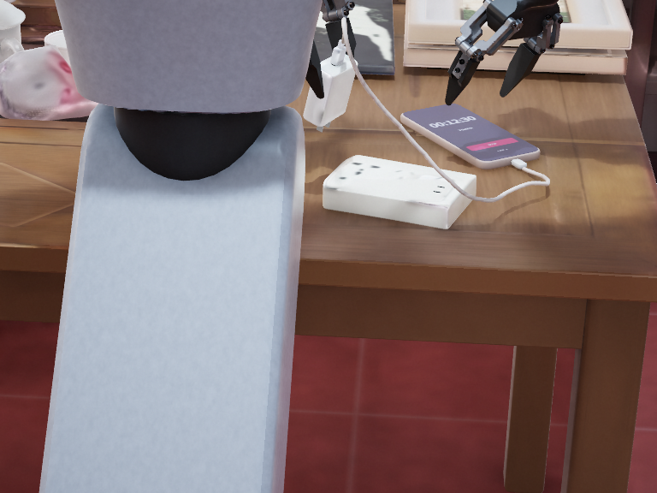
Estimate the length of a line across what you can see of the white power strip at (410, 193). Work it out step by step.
Actual size ≈ 13.8 cm
Opposite edges: (325, 179), (469, 203)
Size in the image = √((469 − 325)² + (203 − 179)²) = 146 px
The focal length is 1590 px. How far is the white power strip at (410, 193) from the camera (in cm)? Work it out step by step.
Distance from the camera = focal length × actual size / size in the image = 1590 × 13.8 / 146 = 150.3 cm
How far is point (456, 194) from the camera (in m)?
1.474
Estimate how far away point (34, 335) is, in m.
2.724
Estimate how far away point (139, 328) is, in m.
1.177
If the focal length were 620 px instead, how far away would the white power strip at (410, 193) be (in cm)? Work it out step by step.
Distance from the camera = focal length × actual size / size in the image = 620 × 13.8 / 146 = 58.6 cm
